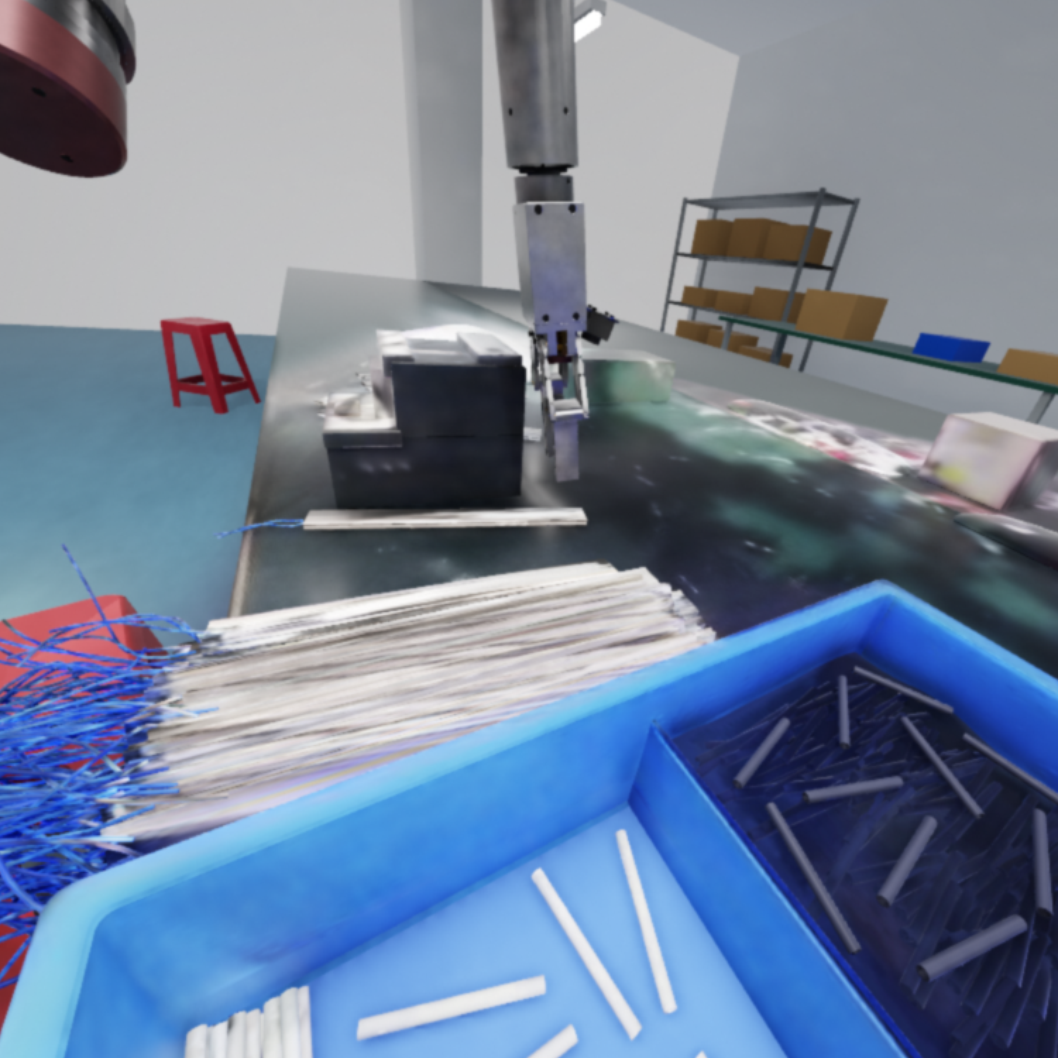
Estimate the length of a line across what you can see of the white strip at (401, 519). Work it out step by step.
True span ≈ 30.8 cm
Edges: (249, 525), (583, 512)
Span in pixels = √((583 - 249)² + (525 - 512)²) = 334 px
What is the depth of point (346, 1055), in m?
0.152
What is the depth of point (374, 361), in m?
0.464
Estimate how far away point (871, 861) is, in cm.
18.4
